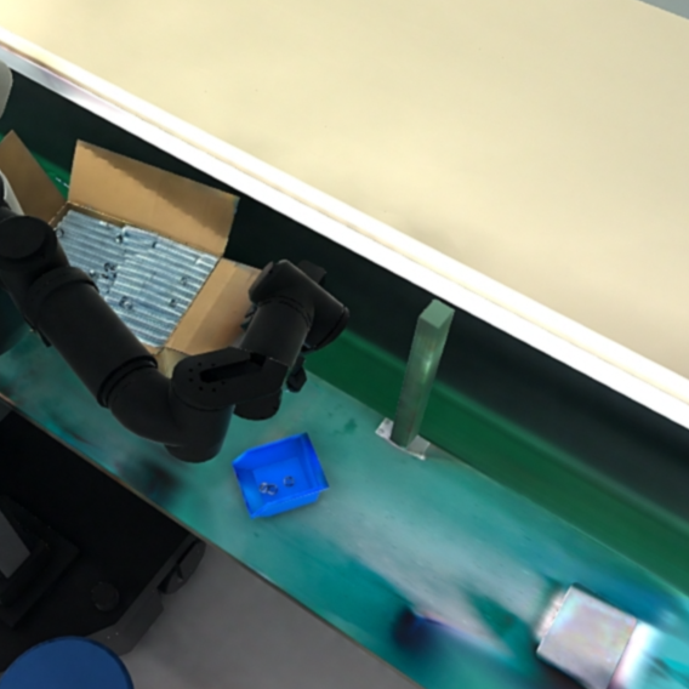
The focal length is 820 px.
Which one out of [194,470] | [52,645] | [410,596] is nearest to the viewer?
[410,596]

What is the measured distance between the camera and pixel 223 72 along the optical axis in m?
1.44

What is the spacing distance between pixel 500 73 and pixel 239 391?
87.9cm

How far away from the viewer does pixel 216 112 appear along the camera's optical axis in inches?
54.41

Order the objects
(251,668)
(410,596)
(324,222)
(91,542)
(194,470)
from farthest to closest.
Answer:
(251,668) > (91,542) > (194,470) > (410,596) > (324,222)

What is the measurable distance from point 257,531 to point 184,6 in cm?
97.4

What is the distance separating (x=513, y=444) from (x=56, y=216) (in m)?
1.01

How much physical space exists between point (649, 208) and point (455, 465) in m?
0.56

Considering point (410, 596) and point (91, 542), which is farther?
point (91, 542)

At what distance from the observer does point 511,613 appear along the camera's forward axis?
138.0 cm

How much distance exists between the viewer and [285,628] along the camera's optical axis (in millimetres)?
2066

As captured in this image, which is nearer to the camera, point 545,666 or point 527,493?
point 545,666

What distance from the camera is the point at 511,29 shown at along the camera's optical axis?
1.56 meters

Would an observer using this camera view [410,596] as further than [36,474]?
No

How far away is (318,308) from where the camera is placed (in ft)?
3.65

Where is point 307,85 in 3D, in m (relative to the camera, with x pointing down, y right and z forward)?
(-0.444, -0.065, 1.437)

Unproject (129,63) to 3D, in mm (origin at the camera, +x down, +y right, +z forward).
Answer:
(-488, -376, 1439)

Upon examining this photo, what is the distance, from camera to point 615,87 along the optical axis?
1.49 m

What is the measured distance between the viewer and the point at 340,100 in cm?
142.0

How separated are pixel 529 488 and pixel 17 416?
1.28 metres

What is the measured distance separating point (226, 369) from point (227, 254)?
91.9 centimetres

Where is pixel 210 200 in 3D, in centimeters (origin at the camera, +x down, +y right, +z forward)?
(-27.7, -25.9, 159.0)

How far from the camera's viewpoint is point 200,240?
161.7 cm
